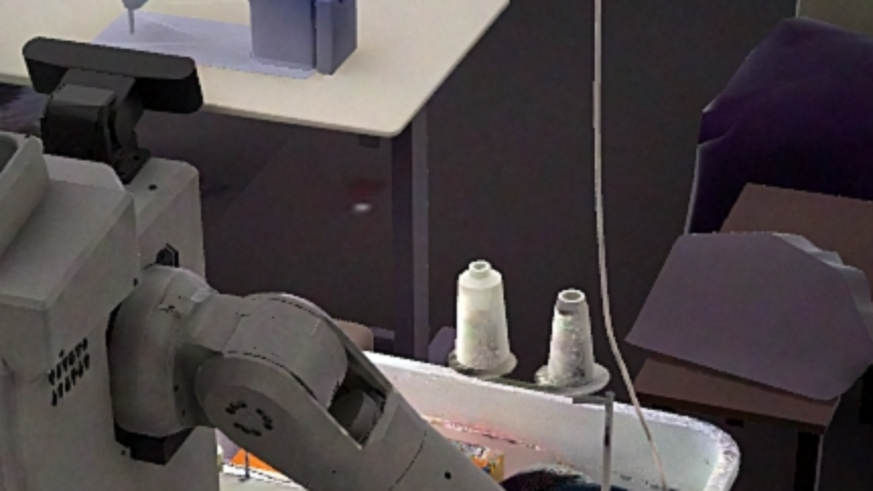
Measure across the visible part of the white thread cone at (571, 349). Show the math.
True size ≈ 11.6 cm
Edge pixels: (571, 290), (571, 387)
Apparent size = 387 - 290 = 97 px
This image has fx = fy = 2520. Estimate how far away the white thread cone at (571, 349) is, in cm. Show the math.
Depth = focal length * true size / apparent size = 2520 * 11.6 / 97 = 301.4 cm
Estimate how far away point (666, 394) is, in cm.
408.2
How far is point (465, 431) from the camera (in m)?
3.608
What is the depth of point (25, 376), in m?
2.078
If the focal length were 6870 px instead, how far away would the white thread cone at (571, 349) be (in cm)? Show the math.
Depth = focal length * true size / apparent size = 6870 * 11.6 / 97 = 821.6 cm
